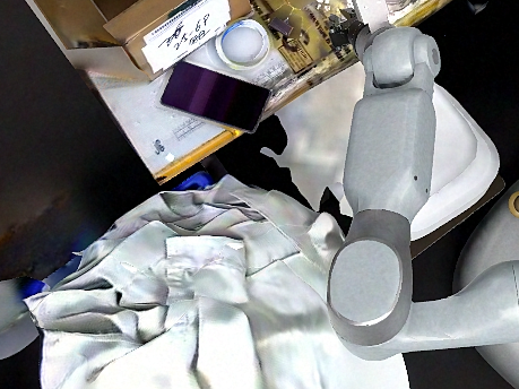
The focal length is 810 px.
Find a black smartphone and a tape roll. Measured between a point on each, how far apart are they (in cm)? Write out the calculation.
Black smartphone: at (234, 111), depth ≈ 133.2 cm
Tape roll: at (243, 65), depth ≈ 134.7 cm
Gap in the image plane ≈ 7.9 cm
Depth gap = 134.7 - 133.2 = 1.5 cm
Total distance = √(gap in the image plane² + depth gap²) = √(7.9² + 1.5²) = 8.0 cm
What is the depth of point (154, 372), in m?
1.267
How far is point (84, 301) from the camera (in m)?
1.337
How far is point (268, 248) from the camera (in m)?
1.454
